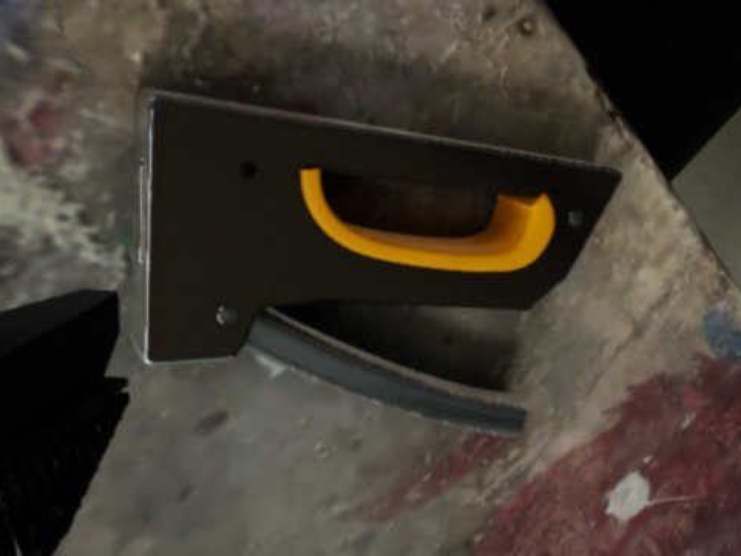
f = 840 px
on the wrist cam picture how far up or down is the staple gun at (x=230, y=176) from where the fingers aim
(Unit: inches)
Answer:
Shift 0.9 in down to line up.
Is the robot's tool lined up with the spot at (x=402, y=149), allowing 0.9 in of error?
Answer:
No.
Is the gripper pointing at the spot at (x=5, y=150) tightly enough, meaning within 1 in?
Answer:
No.
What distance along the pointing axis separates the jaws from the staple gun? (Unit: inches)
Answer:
I'd say 2.0 in.
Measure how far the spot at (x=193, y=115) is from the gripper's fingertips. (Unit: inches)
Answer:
My estimate: 1.8 in.
